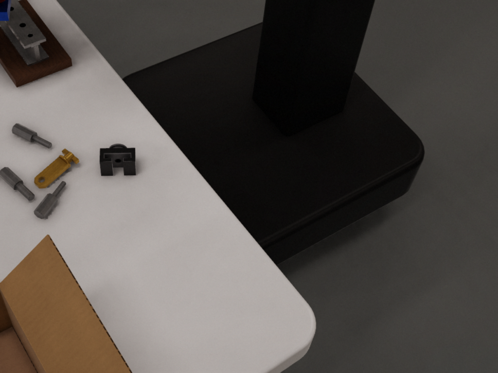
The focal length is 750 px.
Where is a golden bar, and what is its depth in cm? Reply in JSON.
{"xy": [56, 171], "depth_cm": 93.7}
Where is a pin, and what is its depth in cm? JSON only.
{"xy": [29, 135], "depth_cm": 96.4}
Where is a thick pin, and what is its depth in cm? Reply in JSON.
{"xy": [9, 174], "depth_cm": 92.5}
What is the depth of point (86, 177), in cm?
95.1
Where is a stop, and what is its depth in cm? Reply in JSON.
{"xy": [110, 159], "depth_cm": 93.3}
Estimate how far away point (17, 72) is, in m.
1.02
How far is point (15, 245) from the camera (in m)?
0.88
